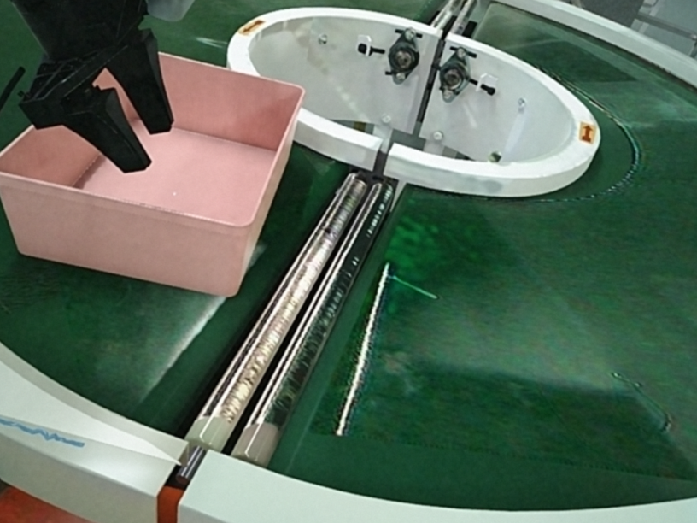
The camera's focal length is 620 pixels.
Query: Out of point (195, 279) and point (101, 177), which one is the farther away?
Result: Point (101, 177) is further.
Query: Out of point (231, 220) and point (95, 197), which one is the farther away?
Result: Point (231, 220) is further.
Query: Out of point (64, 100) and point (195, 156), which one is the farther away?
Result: Point (195, 156) is further.
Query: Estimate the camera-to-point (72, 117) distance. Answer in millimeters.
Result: Depth: 447mm.
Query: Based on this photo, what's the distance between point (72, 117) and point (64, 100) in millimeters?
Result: Around 28mm, point to point.
